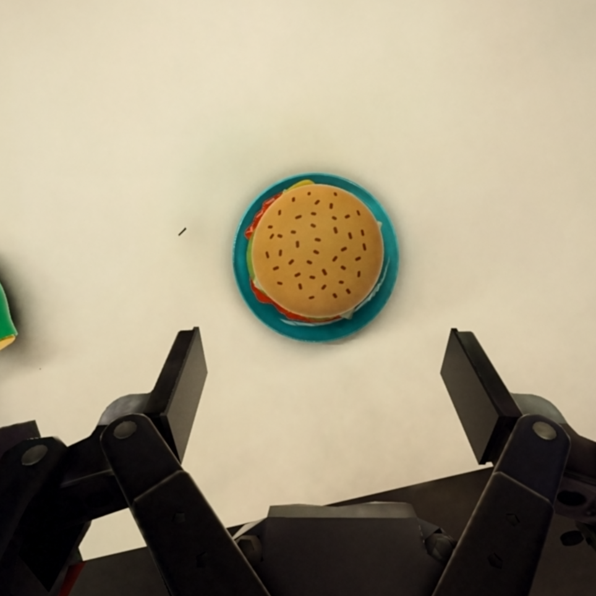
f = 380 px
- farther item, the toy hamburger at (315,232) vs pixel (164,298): pixel (164,298)
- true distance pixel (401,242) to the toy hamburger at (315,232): 90 mm
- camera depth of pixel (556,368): 246 mm
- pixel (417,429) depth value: 253 mm
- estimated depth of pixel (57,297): 245 mm
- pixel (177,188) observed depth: 234 mm
